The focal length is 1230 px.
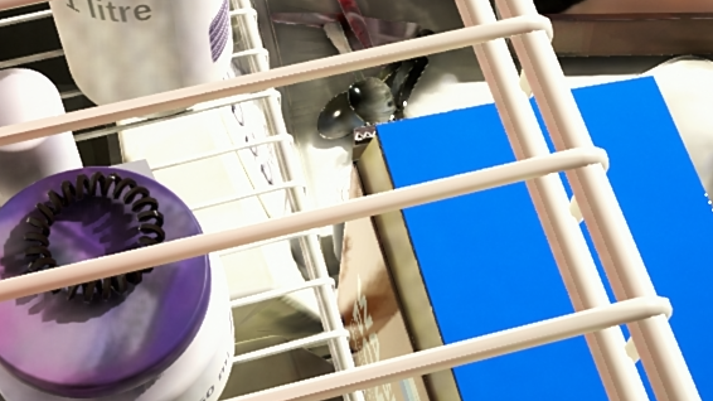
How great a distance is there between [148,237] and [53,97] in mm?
76

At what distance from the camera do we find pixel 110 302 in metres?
0.45

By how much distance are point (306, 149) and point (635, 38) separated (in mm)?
270

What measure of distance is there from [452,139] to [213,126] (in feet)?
0.75

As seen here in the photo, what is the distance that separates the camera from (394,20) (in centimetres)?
100.1

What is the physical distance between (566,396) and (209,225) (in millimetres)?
307

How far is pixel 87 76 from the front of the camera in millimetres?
560

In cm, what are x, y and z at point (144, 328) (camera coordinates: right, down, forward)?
(-7.8, 4.7, 45.0)

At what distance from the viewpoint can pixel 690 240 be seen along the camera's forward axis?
61.2cm

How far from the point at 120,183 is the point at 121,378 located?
7.3 centimetres

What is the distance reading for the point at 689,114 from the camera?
94.0 centimetres

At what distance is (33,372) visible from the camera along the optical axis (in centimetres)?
44.0

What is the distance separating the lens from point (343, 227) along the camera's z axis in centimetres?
83.7

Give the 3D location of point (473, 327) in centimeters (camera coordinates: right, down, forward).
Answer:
(5.4, 5.9, 57.8)

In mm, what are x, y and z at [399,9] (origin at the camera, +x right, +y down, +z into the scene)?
(36, -157, 1007)

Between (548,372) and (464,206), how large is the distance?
3.55 inches

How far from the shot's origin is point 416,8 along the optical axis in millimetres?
1008

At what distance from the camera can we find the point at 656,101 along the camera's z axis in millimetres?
647
